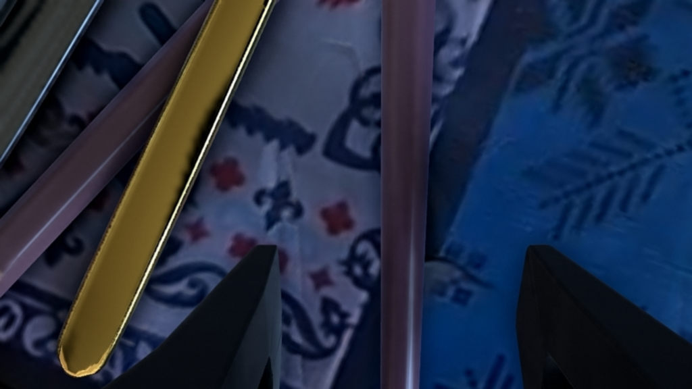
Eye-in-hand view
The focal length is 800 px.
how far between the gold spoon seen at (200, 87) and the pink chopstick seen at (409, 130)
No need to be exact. Between the gold spoon seen at (200, 87) and the pink chopstick seen at (409, 130), the distance is 0.03 metres.
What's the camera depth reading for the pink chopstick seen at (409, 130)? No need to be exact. From where the picture was taken, the pink chopstick seen at (409, 130) is about 0.10 metres away.
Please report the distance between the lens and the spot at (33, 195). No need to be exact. In this image, the depth of the spot at (33, 195) is roughly 0.11 metres.
